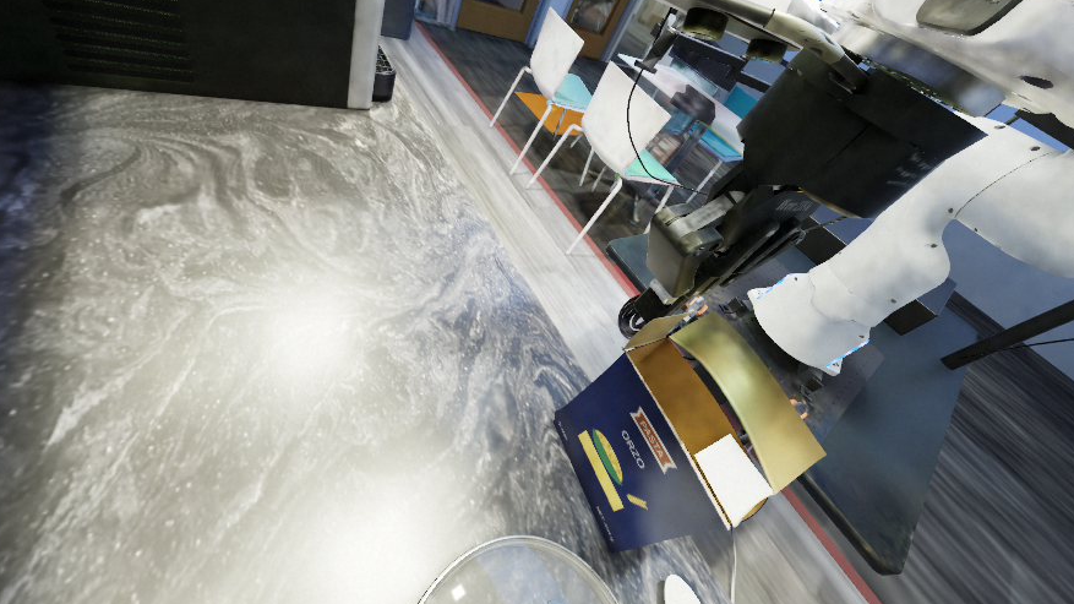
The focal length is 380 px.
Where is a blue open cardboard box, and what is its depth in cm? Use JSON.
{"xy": [661, 439], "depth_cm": 24.6}
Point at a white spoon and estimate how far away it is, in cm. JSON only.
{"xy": [680, 602], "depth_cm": 28.4}
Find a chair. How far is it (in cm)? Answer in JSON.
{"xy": [615, 137], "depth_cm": 174.7}
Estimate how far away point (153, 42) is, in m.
0.406
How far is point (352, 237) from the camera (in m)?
0.408
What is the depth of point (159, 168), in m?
0.377
